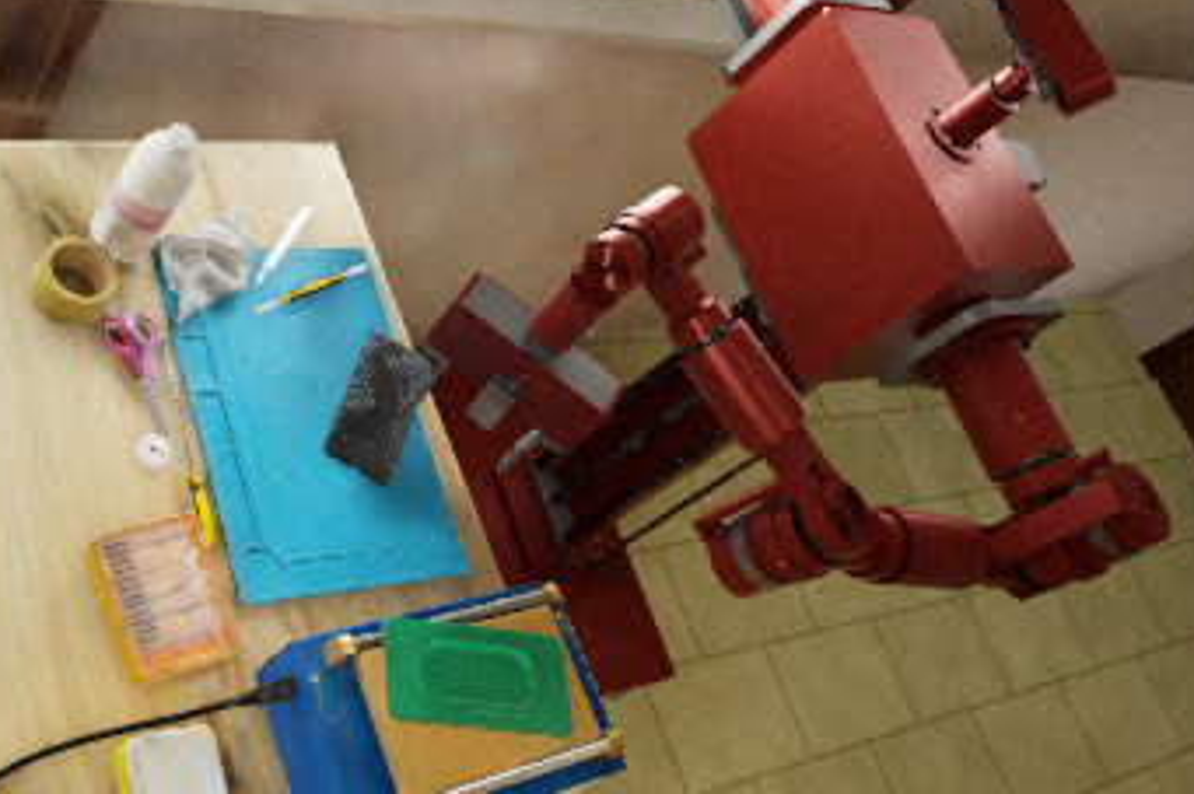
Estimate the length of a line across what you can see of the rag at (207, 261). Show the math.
Physical size ~ 7.0 cm
Endpoints: (192, 227), (222, 293)
Size in the image = sqrt((222 - 192)**2 + (293 - 227)**2) = 72 px
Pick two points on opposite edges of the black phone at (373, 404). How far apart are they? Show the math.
Physical size ~ 7.1 cm
Endpoints: (347, 394), (413, 421)
Size in the image = sqrt((413 - 347)**2 + (421 - 394)**2) = 71 px
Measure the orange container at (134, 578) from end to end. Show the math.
Physical size ~ 12.2 cm
Endpoints: (137, 524), (188, 667)
Size in the image = sqrt((188 - 137)**2 + (667 - 524)**2) = 152 px
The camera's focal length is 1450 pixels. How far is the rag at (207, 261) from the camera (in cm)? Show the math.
Depth = focal length * physical size / size in the image = 1450 * 7.0 / 72 = 141.0 cm
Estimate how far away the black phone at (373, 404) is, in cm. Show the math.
Depth = focal length * physical size / size in the image = 1450 * 7.1 / 71 = 145.0 cm
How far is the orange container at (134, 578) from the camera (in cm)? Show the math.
Depth = focal length * physical size / size in the image = 1450 * 12.2 / 152 = 116.4 cm
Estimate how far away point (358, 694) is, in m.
1.129
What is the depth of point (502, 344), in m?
1.227
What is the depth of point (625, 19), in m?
1.868
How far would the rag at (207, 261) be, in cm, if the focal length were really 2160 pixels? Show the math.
Depth = focal length * physical size / size in the image = 2160 * 7.0 / 72 = 210.0 cm
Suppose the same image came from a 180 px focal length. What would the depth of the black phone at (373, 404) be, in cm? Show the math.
Depth = focal length * physical size / size in the image = 180 * 7.1 / 71 = 18.0 cm
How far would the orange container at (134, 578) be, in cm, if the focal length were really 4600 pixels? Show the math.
Depth = focal length * physical size / size in the image = 4600 * 12.2 / 152 = 369.2 cm
